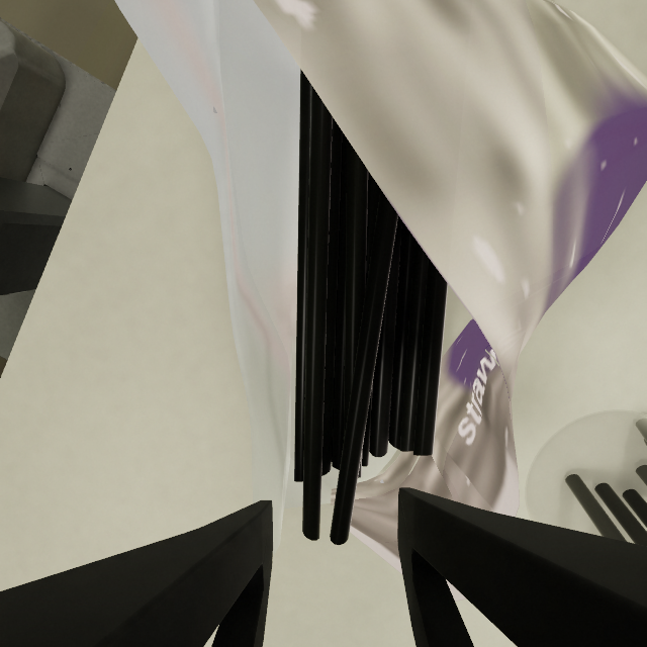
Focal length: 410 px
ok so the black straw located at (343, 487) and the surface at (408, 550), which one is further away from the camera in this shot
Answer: the black straw located at (343, 487)
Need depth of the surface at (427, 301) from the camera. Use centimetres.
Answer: 17.2 cm
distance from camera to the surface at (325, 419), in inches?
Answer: 7.5 in
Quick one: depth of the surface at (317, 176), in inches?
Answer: 6.5 in
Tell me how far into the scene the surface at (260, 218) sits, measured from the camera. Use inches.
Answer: 8.3 in
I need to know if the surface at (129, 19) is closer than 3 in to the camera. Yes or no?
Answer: no
